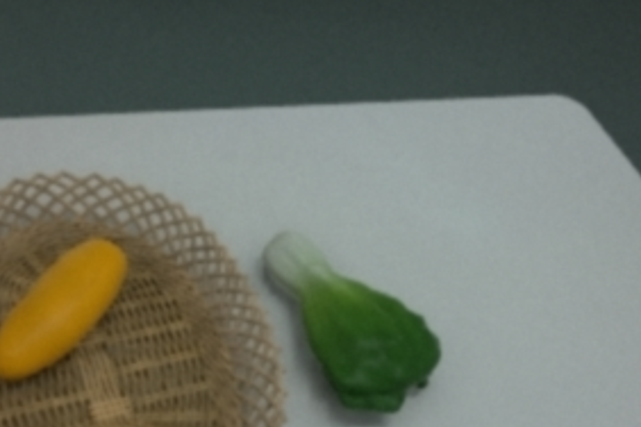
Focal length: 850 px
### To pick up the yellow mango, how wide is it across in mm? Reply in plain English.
Close to 50 mm.

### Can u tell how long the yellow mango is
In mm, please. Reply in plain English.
Roughly 124 mm.

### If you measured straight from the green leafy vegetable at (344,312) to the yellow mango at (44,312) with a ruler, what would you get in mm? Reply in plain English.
I'd say 217 mm.

